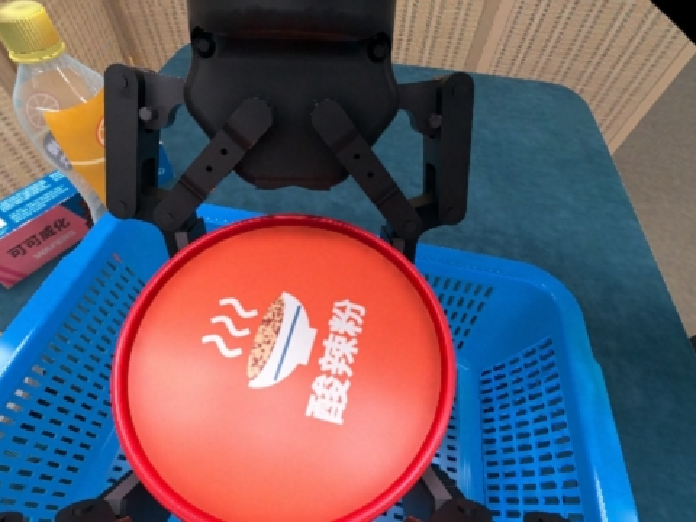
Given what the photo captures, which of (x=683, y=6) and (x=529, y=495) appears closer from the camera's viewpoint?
(x=683, y=6)

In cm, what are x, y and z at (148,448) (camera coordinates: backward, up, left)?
(-10.7, -5.8, 6.1)

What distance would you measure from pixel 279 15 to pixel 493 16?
1.07m

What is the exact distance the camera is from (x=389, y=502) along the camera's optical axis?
10.2 centimetres

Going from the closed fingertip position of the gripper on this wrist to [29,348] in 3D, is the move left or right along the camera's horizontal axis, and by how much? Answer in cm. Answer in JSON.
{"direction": "left", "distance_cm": 16.9}

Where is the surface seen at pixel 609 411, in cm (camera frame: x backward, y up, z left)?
(-21.4, -8.4, -14.4)

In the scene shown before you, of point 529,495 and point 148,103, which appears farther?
point 529,495

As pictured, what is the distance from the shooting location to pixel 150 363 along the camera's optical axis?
0.12m

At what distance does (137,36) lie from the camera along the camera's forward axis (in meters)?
1.06

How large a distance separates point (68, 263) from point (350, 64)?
232mm

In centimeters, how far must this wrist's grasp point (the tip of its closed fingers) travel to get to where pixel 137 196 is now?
12.8

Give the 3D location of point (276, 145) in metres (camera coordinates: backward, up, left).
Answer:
(-0.141, 0.045, 0.029)

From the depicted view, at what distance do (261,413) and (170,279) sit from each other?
0.07 m

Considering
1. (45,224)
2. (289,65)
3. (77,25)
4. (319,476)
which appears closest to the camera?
(319,476)

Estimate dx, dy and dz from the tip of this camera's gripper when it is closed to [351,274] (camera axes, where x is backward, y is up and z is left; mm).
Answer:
(-8, 78, -24)

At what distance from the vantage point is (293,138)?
141 mm

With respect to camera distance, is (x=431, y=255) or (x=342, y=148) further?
(x=431, y=255)

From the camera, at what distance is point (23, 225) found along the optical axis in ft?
1.04

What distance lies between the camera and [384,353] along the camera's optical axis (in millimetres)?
132

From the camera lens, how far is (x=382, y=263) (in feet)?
0.51

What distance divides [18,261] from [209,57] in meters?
0.35

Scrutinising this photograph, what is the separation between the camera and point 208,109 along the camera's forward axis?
0.438ft

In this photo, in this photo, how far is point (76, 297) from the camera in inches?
9.17

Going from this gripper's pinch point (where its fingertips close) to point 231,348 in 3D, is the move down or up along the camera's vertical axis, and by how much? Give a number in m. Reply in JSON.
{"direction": "up", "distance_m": 0.052}

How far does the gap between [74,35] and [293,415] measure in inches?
44.30

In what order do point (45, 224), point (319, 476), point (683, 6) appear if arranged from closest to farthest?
point (683, 6)
point (319, 476)
point (45, 224)

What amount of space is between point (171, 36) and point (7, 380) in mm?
1150
